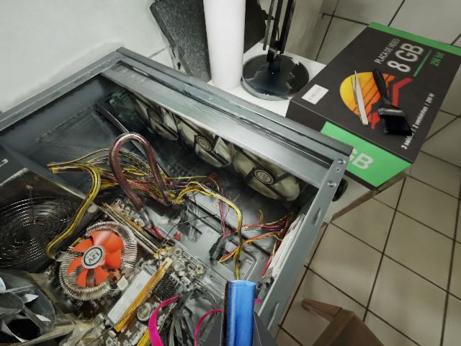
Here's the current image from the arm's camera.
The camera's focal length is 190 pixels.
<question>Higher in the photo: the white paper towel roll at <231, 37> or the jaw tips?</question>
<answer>In the photo, the white paper towel roll at <231, 37> appears higher than the jaw tips.</answer>
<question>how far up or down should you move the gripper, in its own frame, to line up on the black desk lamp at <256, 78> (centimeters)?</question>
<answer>You'd move 27.6 cm up.</answer>
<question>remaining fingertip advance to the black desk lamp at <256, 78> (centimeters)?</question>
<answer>30.8 cm.</answer>
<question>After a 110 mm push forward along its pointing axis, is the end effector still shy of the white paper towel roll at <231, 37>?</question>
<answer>Yes</answer>
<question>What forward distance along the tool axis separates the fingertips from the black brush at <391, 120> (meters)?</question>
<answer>Something like 0.153 m.</answer>
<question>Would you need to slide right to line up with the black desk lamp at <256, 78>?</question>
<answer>Yes</answer>
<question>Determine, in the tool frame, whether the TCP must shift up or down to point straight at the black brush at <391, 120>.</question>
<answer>You'd move up.</answer>
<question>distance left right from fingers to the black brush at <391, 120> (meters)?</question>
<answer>For the black brush at <391, 120>: 0.207 m right.</answer>
